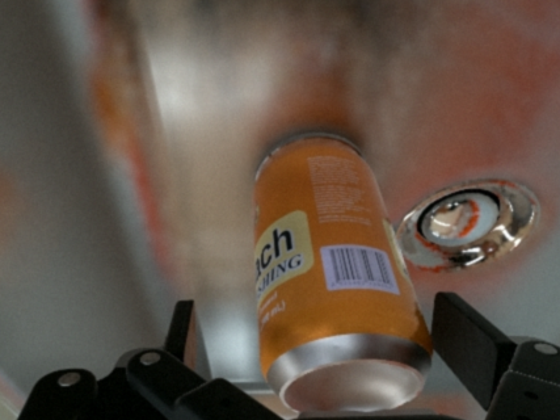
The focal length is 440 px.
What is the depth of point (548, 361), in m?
0.106
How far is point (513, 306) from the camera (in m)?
0.288
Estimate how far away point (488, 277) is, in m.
0.268
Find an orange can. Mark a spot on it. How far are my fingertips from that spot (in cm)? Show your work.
Where the fingertips would meet: at (308, 304), depth ≈ 16.9 cm
Orange can: at (328, 244), depth ≈ 14.4 cm
Ahead = object depth - fingertip depth = 14.4 - 16.9 = -2.5 cm
Right of the fingertips ≈ 0.3 cm
Down from the fingertips ≈ -2.4 cm
Straight-line distance = sqrt(ahead^2 + right^2 + down^2) = sqrt((-2.5)^2 + 0.3^2 + (-2.4)^2) = 3.5 cm
